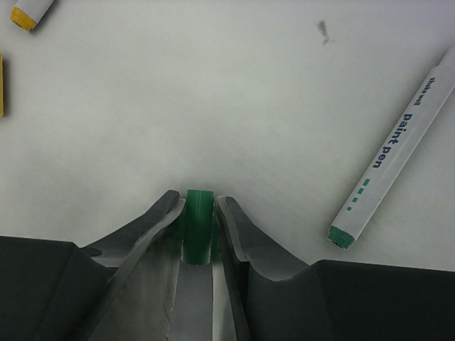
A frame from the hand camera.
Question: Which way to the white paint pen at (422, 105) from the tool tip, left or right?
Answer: right

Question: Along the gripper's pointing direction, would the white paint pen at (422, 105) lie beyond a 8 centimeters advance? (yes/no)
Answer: no

